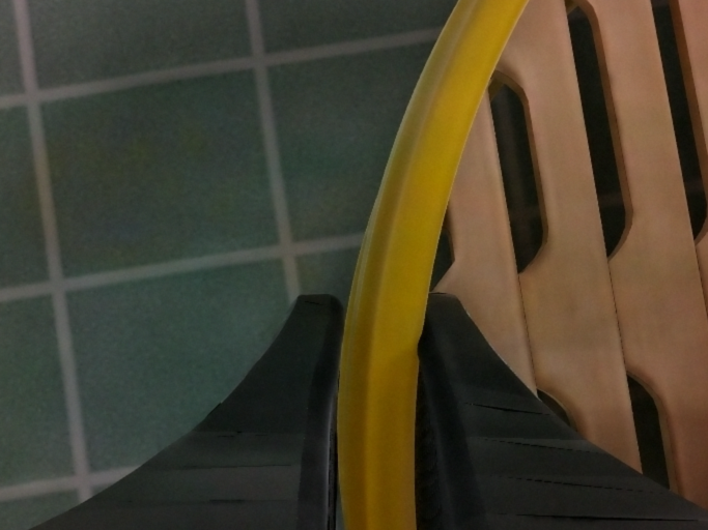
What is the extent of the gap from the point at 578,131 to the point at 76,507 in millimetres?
104

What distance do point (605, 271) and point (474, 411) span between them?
65 millimetres

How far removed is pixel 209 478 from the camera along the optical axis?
6.8 centimetres

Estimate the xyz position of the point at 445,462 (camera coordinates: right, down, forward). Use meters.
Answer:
(0.008, 0.017, 0.075)

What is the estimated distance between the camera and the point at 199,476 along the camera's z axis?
0.07 metres

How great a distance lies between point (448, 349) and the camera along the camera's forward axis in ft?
0.32

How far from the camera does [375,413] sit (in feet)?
0.32

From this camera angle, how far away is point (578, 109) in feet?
0.47

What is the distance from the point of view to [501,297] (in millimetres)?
140

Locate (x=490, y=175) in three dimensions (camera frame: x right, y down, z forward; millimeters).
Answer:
(22, -14, 142)

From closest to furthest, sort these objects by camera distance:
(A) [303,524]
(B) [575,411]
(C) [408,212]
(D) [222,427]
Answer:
(A) [303,524] < (D) [222,427] < (C) [408,212] < (B) [575,411]

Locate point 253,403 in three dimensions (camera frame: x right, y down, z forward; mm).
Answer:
(-9, 13, 84)

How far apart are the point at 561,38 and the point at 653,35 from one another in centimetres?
1.5

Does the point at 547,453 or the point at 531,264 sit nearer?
the point at 547,453

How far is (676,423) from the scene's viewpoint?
0.14m

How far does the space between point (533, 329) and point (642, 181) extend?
0.03 metres

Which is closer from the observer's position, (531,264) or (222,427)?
(222,427)

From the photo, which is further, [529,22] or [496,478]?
[529,22]

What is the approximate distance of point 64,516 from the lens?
0.06m

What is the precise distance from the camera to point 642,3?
0.14 meters

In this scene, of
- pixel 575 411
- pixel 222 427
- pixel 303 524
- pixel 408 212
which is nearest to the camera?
pixel 303 524

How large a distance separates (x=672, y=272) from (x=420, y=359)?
0.06 metres

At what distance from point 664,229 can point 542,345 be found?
1.05 inches
